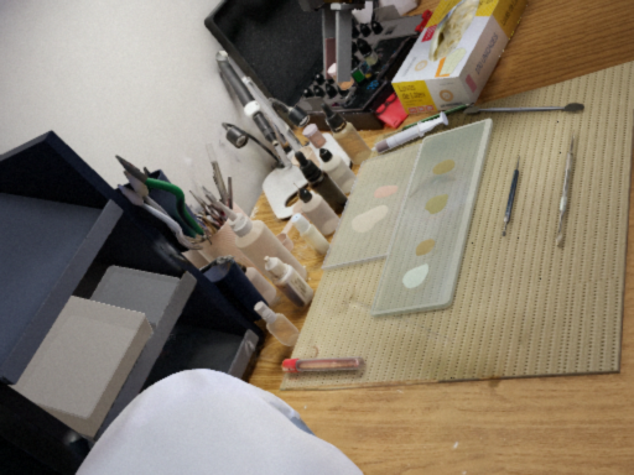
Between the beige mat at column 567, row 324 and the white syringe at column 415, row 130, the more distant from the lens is the white syringe.
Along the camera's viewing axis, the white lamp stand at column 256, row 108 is 1.052 metres out.
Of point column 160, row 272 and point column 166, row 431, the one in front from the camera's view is point column 166, row 431.
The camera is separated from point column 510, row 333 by 0.682 metres.
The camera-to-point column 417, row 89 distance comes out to 1.009 metres.
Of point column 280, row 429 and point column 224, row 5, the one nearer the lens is point column 280, row 429.
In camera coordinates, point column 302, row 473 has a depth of 0.504 metres.
